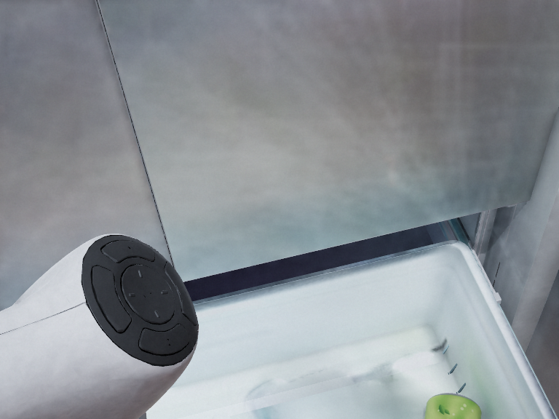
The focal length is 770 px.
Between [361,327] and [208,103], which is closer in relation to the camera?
[208,103]

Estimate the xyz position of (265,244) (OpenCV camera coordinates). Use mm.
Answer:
(-15, 37, 810)

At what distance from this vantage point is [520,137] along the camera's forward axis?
2.547 ft

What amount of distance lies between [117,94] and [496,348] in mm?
539

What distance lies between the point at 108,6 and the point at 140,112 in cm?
10.5

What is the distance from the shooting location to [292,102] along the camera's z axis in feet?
2.178

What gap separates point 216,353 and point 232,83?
1.511 feet

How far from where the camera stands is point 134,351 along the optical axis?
0.335 meters

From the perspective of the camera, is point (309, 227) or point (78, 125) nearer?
point (78, 125)

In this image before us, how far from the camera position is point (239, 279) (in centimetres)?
116.3

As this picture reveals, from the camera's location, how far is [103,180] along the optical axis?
2.241ft

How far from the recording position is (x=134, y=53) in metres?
0.585

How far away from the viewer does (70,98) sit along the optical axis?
0.606 meters

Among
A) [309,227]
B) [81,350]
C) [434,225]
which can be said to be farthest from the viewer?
[434,225]

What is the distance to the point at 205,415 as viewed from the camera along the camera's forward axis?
98.1 centimetres

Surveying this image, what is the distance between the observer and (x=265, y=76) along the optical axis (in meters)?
0.634

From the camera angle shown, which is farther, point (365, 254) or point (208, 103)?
point (365, 254)

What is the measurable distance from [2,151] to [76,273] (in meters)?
0.331

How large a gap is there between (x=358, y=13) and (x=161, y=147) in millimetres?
202

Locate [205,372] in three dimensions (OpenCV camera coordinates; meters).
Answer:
(-0.096, 0.212, 1.003)

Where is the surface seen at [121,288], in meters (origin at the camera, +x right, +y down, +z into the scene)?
(-0.073, 0.036, 0.354)

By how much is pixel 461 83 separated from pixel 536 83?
0.265 ft

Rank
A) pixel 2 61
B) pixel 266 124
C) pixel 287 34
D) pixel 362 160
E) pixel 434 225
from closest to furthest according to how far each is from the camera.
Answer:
pixel 2 61 → pixel 287 34 → pixel 266 124 → pixel 362 160 → pixel 434 225
